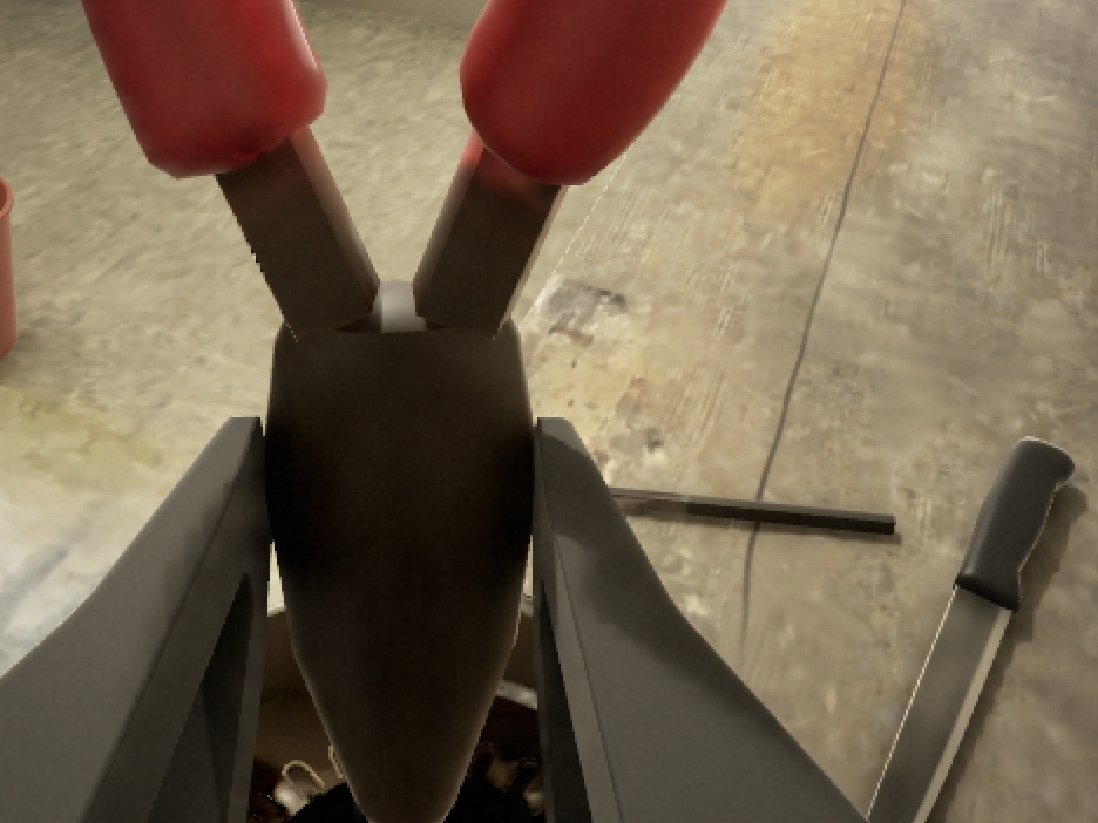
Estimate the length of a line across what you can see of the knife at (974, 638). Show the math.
Real size ~ 1.9 cm
Opposite edges: (940, 624), (996, 647)
Apparent size = sqrt((996 - 940)**2 + (647 - 624)**2) = 61 px
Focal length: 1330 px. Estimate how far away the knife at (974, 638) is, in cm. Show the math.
Depth = focal length * real size / apparent size = 1330 * 1.9 / 61 = 41.4 cm
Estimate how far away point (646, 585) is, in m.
0.10
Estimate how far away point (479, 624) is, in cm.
13.4
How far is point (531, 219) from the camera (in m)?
0.12
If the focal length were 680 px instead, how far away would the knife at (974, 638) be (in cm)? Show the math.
Depth = focal length * real size / apparent size = 680 * 1.9 / 61 = 21.2 cm
